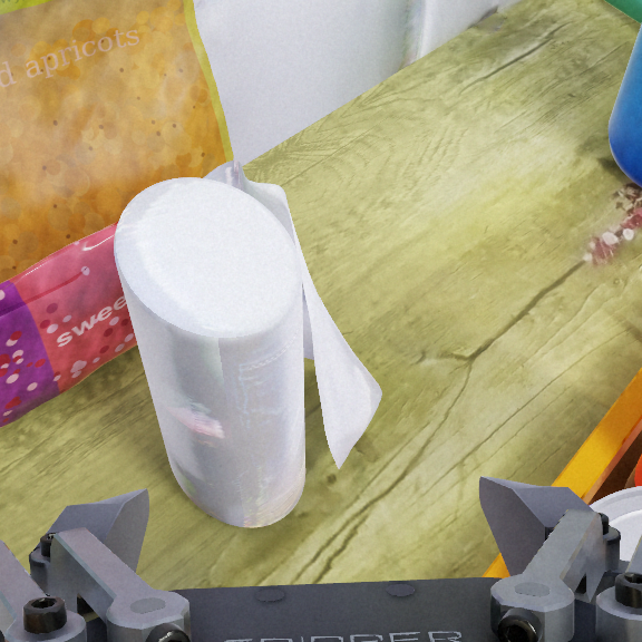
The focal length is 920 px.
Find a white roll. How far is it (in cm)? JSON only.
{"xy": [224, 444], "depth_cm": 36.4}
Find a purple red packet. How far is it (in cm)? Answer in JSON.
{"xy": [47, 324], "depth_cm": 41.9}
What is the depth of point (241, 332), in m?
0.307
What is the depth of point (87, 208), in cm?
44.7
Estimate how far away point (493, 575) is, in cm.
36.2
